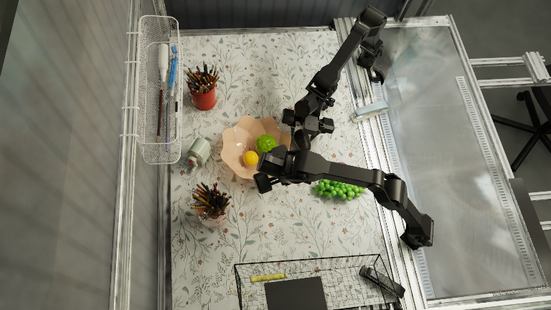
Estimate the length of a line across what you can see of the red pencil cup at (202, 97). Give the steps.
Real span ≈ 9.0 cm
Edge pixels: (190, 97), (215, 97)
Apparent span = 215 − 190 = 25 px
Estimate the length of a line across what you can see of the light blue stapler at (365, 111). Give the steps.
Real span ≈ 15.4 cm
Edge pixels: (350, 117), (387, 104)
Apparent span = √((387 − 350)² + (117 − 104)²) = 39 px
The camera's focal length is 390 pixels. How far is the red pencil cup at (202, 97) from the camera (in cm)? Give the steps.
Depth = focal length × real span ÷ apparent span = 390 × 9.0 ÷ 25 = 140.4 cm
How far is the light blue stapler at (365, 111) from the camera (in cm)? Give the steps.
Depth = focal length × real span ÷ apparent span = 390 × 15.4 ÷ 39 = 154.0 cm
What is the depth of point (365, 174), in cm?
99.0
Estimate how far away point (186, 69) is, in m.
1.556
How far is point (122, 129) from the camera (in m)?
0.913
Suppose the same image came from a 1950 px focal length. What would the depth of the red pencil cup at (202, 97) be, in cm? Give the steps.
Depth = focal length × real span ÷ apparent span = 1950 × 9.0 ÷ 25 = 702.0 cm
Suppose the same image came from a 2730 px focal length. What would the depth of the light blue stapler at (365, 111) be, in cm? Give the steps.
Depth = focal length × real span ÷ apparent span = 2730 × 15.4 ÷ 39 = 1078.0 cm
